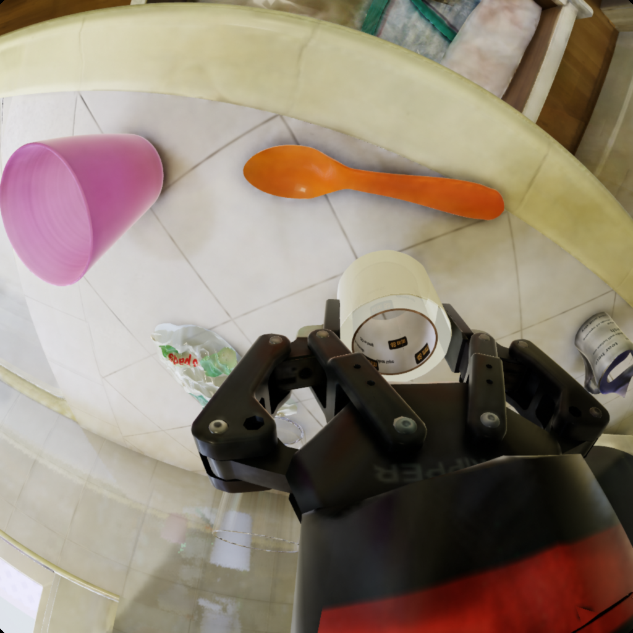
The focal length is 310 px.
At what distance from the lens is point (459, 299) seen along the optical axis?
0.21 meters

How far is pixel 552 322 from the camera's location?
0.702 feet

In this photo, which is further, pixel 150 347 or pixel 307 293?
pixel 150 347

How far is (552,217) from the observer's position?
15.9cm

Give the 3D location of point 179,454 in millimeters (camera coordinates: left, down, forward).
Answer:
(207, 209, 400)

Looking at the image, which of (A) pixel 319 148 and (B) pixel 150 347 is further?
(B) pixel 150 347

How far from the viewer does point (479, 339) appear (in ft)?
0.39

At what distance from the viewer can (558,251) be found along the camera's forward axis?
0.18 meters

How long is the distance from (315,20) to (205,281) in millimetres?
185

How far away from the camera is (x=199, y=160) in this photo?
16.1cm

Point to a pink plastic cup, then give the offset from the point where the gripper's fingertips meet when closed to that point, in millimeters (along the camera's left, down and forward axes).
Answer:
(107, 186), offset (133, -56, -64)

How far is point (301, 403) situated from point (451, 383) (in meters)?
0.21

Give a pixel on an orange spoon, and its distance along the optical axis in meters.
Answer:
[316, 178], 0.163 meters

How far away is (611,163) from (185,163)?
1.26m

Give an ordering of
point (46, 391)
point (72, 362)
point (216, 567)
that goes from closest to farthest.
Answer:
1. point (72, 362)
2. point (216, 567)
3. point (46, 391)

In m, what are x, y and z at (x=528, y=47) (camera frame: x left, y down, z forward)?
(-0.236, -0.299, 0.185)

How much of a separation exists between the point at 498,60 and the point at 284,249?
1.061ft

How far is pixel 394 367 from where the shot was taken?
16.0 cm

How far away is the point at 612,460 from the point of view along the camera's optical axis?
0.840 feet
